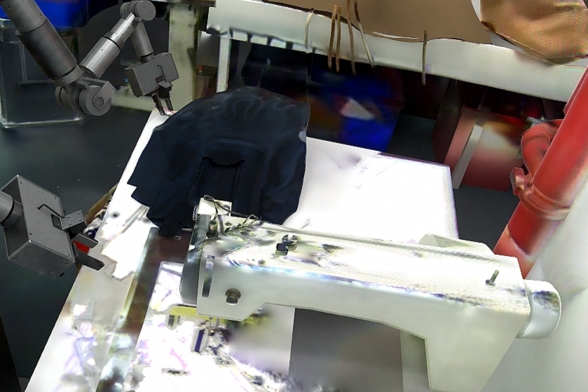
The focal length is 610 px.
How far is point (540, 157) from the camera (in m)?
1.952
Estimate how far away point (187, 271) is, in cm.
114.3
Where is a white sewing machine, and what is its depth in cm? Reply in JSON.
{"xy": [488, 314], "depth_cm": 119.1}
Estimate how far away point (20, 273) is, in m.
2.552
